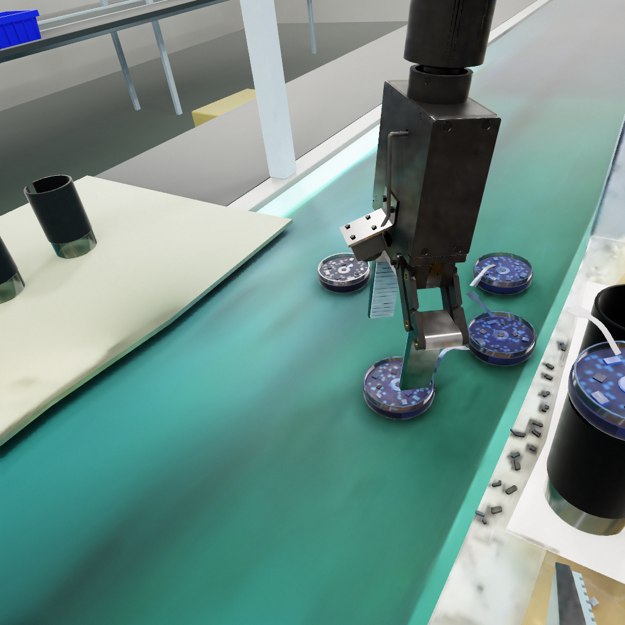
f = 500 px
Q: How much further from the camera does the spot at pixel (359, 92) appear to be than the spot at pixel (356, 266)? (in cm) Reply in plain English.
A: The gap is 60.9 cm.
Q: How much further from the camera does the spot at pixel (261, 211) appear to be than the spot at pixel (606, 561)? (in cm) Reply in plain English.
A: The gap is 48.6 cm.
Q: How much further from the camera does the spot at pixel (343, 241) appear to be than the spot at pixel (305, 304)? (in cm) Reply in plain English.
A: The gap is 10.6 cm.
